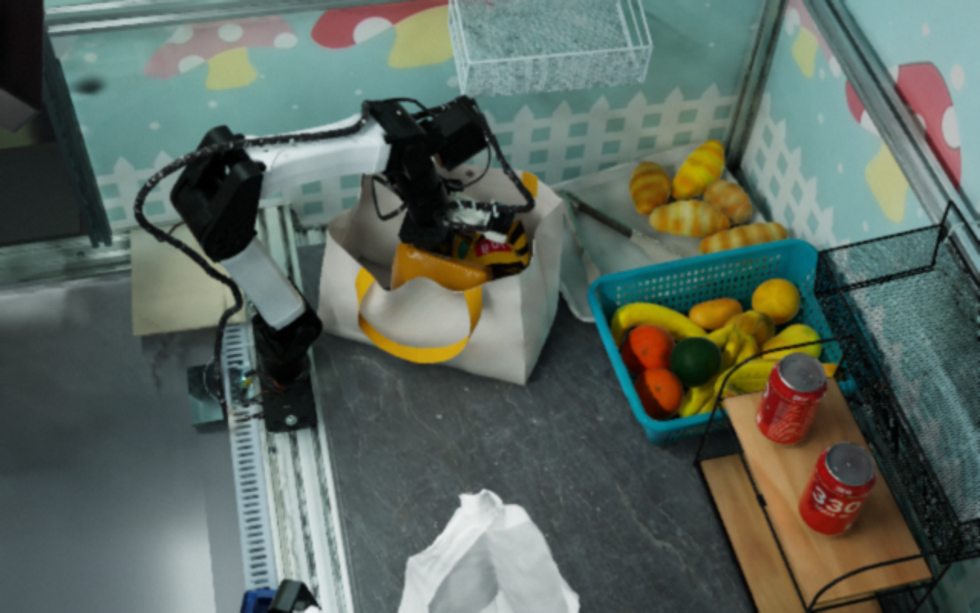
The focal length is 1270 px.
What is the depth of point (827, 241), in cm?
184.1
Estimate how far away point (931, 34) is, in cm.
148.9
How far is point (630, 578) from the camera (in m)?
1.613
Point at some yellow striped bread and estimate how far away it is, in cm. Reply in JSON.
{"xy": [703, 173], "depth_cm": 198.8}
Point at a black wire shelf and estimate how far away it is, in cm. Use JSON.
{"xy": [758, 531], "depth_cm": 164.2}
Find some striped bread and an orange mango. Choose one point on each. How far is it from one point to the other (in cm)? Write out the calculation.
Striped bread: pixel (679, 216), depth ≈ 193.3 cm
Orange mango: pixel (700, 314), depth ≈ 181.7 cm
Difference across the image ≈ 14.9 cm
Depth difference = 193.3 - 181.7 = 11.6 cm
Straight-line distance = √(difference across the image² + depth difference²) = √(14.9² + 11.6²) = 18.9 cm
